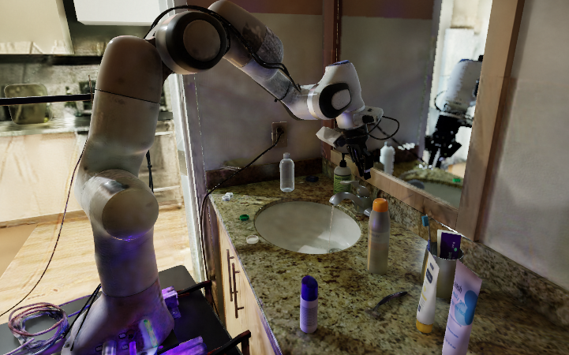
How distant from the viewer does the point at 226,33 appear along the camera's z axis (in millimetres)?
662

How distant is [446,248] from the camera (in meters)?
0.774

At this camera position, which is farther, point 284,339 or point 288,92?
point 288,92

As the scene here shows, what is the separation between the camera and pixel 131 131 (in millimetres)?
600

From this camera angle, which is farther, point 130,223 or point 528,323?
point 528,323

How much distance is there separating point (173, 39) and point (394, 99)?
2.450ft

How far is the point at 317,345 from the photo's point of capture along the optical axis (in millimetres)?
653

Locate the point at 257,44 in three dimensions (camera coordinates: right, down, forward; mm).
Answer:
(-55, -276, 699)

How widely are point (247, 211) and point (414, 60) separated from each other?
74.6cm

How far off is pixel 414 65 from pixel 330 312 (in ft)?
2.391

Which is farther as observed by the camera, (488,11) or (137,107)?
(488,11)

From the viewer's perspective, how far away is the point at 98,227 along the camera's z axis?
1.901 ft

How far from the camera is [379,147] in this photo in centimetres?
119.0

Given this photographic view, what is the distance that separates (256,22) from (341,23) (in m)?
0.743

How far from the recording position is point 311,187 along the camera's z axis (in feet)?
4.772

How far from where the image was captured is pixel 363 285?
32.29 inches

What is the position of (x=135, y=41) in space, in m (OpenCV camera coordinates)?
(-0.259, -0.236, 0.588)
